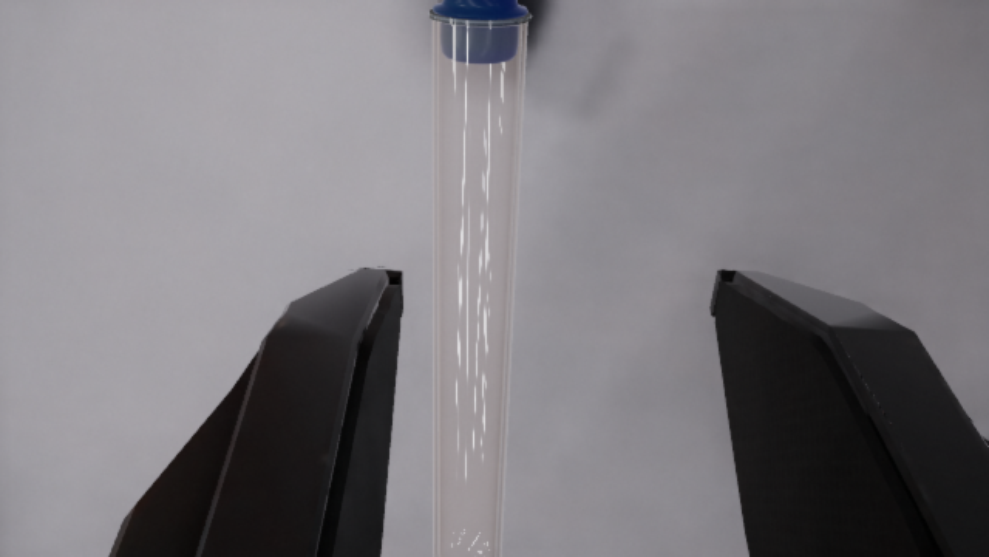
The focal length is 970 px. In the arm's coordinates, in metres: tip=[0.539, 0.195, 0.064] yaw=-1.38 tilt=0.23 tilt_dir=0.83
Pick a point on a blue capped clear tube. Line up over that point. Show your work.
Blue capped clear tube: at (462, 240)
Spot straight below the gripper: (588, 180)
Offset right in the image ≈ -0.016 m
Offset up in the image ≈ -0.006 m
Image right, in the arm's axes = (cos(yaw), sin(yaw)) = (cos(-1.38), sin(-1.38)) = (0.190, -0.982)
Image up, in the arm's axes = (-sin(yaw), cos(yaw)) = (0.982, 0.190)
Move = offset right × image right + offset up × image up = -0.016 × (0.190, -0.982) + (-0.006) × (0.982, 0.190) = (-0.009, 0.015) m
Goal = tip + move = (0.539, 0.195) + (-0.009, 0.015) = (0.530, 0.210) m
Length of the move = √((-0.009)² + 0.015²) = 0.017 m
Already lined up (within 0.02 m)? 0.017 < 0.02, so yes
